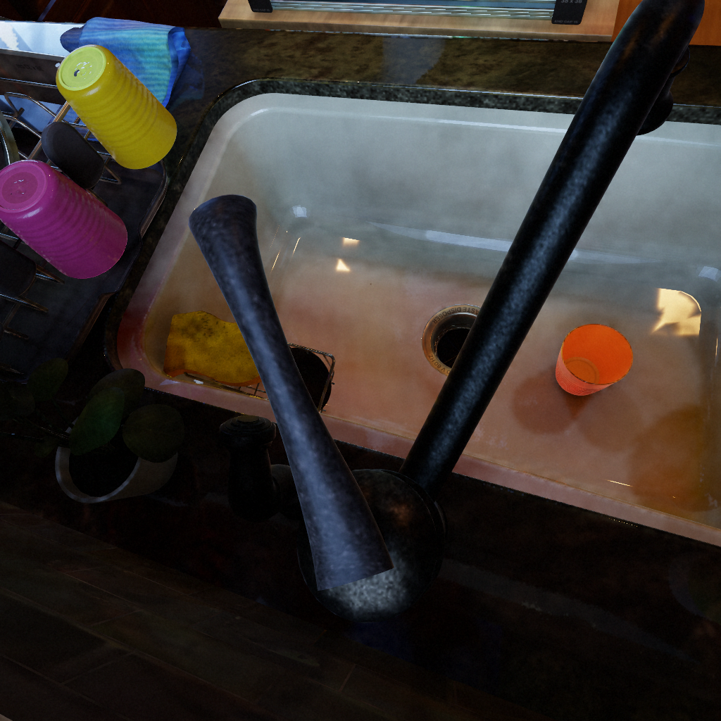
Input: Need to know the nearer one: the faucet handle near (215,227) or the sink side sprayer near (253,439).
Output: the faucet handle
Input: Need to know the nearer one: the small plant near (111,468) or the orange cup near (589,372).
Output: the small plant
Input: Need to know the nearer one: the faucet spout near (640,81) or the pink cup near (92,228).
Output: the faucet spout
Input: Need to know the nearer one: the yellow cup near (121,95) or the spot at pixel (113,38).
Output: the yellow cup near (121,95)
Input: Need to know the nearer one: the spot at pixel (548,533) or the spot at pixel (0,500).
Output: the spot at pixel (548,533)
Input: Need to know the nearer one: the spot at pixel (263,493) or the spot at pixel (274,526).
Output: the spot at pixel (263,493)
